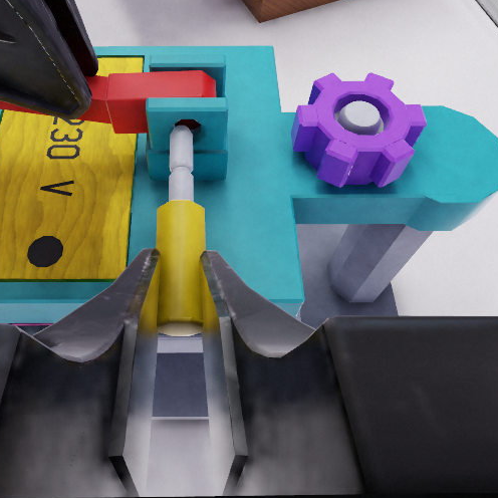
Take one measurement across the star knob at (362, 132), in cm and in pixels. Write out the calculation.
True size ≈ 4.4 cm
Edges: (301, 105), (412, 154)
Size in pixels = sqrt((412 - 301)^2 + (154 - 105)^2) = 121 px
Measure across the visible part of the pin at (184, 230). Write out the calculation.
True size ≈ 1.5 cm
Edges: (156, 230), (204, 230)
Size in pixels = 204 - 156 = 48 px
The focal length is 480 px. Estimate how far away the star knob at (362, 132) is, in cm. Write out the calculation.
Depth = focal length * true size / size in pixels = 480 * 4.4 / 121 = 17.5 cm
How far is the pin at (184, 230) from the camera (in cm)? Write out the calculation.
Depth = focal length * true size / size in pixels = 480 * 1.5 / 48 = 15.0 cm
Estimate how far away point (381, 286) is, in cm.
27.8
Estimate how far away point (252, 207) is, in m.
0.18
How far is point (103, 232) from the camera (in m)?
0.18
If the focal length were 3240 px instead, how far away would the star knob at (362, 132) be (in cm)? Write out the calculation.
Depth = focal length * true size / size in pixels = 3240 * 4.4 / 121 = 117.8 cm
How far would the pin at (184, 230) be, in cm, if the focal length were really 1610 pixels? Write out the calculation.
Depth = focal length * true size / size in pixels = 1610 * 1.5 / 48 = 50.3 cm
